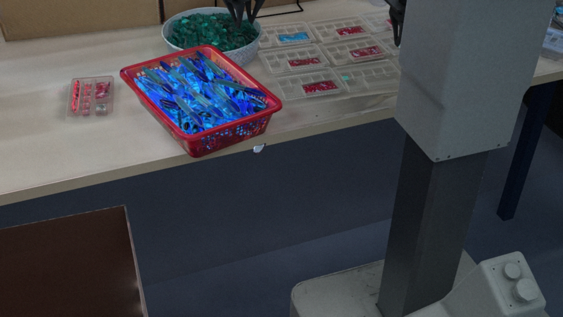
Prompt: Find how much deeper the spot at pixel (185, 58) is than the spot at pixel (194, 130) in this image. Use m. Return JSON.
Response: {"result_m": 0.22}

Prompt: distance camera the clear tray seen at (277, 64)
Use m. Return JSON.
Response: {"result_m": 1.57}

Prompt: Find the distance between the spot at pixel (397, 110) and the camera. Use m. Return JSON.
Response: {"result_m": 1.27}

